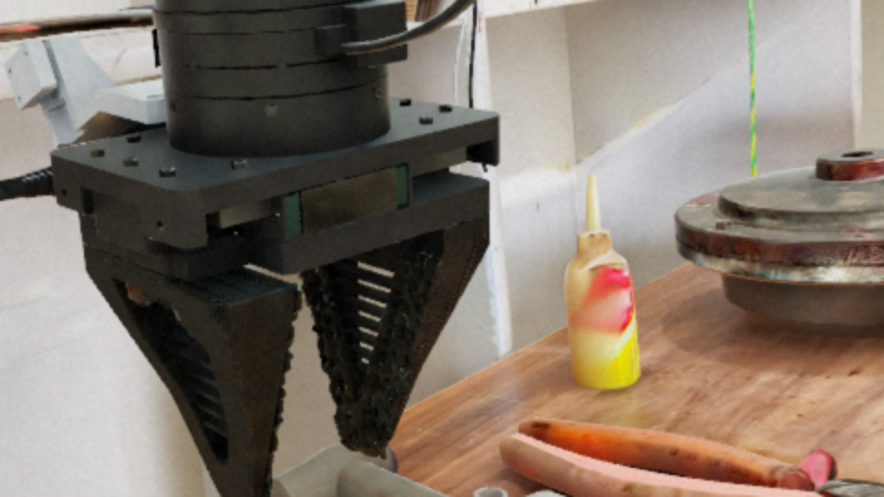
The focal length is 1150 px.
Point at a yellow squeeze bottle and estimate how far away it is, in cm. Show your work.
Position in the image: (610, 353)
Endpoints: (589, 175), (607, 388)
Apparent size = sqrt((607 - 589)^2 + (388 - 175)^2) = 214 px
True size: about 11.8 cm
Distance = focal length * true size / apparent size = 1150 * 11.8 / 214 = 63.4 cm
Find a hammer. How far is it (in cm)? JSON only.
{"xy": [375, 492], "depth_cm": 47.5}
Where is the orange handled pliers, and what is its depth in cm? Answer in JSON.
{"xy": [574, 468], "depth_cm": 50.1}
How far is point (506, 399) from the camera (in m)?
0.641
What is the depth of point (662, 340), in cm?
70.7
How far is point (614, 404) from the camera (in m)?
0.613
